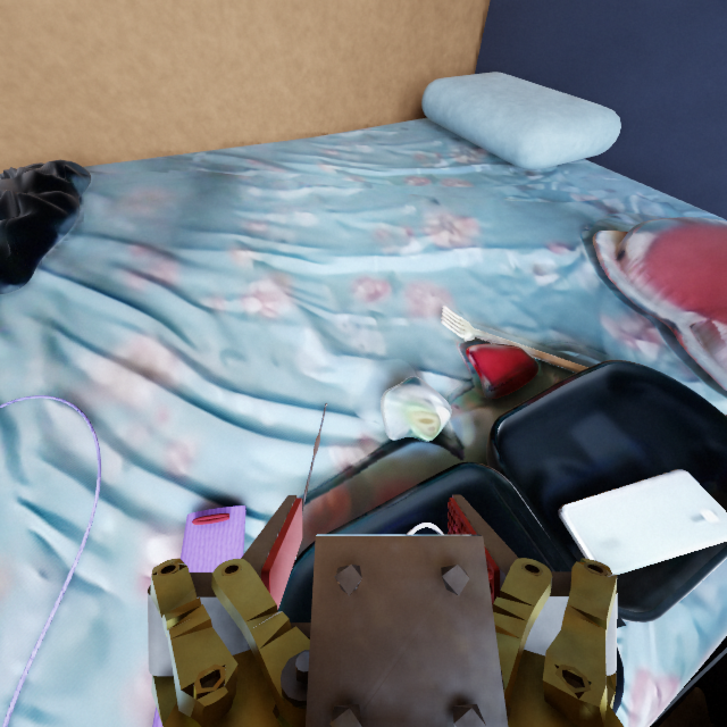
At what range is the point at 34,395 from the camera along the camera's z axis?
1.279ft

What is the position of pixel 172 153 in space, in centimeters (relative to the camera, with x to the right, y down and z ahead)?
(-61.0, -66.8, 99.9)

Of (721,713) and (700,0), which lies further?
(700,0)

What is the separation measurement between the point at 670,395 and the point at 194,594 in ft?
1.673

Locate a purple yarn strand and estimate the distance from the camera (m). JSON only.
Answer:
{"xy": [67, 582], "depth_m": 0.279}

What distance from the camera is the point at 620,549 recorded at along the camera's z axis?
27.9cm

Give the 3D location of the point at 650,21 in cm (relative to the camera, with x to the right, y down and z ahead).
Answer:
(69.4, -82.9, 75.9)

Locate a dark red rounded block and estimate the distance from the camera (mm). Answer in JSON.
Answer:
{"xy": [511, 360], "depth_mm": 427}

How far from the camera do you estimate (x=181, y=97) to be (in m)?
0.917

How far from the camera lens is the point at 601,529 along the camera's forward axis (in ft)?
0.955

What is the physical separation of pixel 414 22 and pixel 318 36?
0.344 meters

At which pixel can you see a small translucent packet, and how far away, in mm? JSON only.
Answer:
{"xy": [402, 418], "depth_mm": 368}

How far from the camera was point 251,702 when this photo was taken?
0.210 ft

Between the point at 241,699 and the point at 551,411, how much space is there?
0.393 metres

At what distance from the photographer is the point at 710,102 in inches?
28.41

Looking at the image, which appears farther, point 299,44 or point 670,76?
point 299,44

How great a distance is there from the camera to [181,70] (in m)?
0.880

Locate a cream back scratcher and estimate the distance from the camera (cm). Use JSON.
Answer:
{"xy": [471, 333], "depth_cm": 47.3}

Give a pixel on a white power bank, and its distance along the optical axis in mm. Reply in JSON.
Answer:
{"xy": [662, 531], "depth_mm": 282}

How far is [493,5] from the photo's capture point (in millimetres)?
1064

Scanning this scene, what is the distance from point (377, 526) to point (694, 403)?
390 millimetres

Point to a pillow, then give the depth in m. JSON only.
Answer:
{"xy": [579, 132], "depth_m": 0.781}

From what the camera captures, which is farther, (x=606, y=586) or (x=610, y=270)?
(x=610, y=270)
